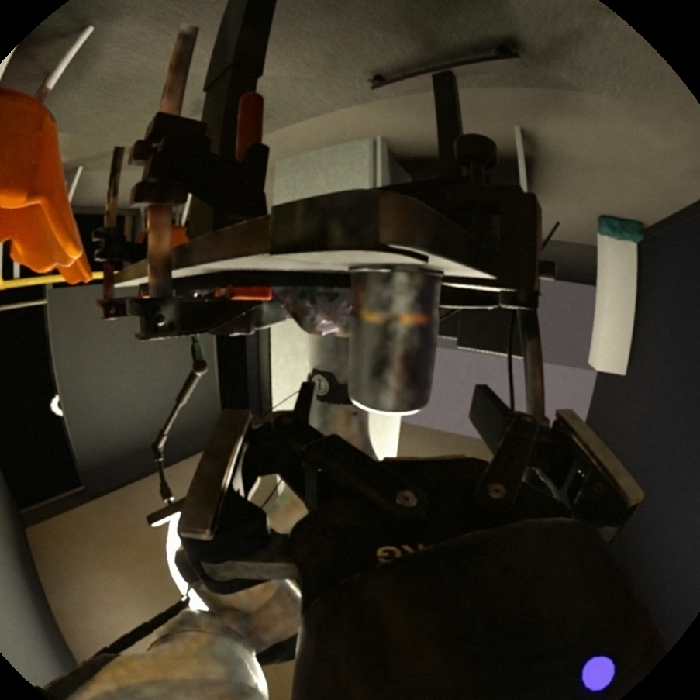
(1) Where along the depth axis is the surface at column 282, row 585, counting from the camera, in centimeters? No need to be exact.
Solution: 28 cm
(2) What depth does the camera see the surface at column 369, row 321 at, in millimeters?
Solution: 164 mm
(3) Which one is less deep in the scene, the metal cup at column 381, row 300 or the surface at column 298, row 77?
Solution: the metal cup at column 381, row 300
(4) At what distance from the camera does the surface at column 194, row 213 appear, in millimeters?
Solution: 309 mm
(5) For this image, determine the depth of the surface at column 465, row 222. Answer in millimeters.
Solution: 374 mm
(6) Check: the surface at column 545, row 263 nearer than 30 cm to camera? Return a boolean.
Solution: true
